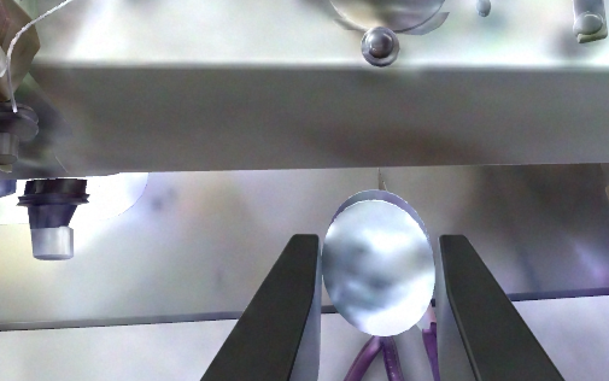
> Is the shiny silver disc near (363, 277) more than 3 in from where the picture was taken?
Yes
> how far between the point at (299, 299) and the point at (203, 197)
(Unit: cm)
Around 36.1 cm.
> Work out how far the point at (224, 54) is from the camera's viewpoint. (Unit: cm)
It's roughly 24.2 cm from the lens.
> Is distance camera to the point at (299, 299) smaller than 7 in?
Yes
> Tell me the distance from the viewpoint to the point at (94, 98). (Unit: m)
0.261 m, roughly.
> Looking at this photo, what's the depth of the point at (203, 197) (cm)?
I'd say 46.4 cm.
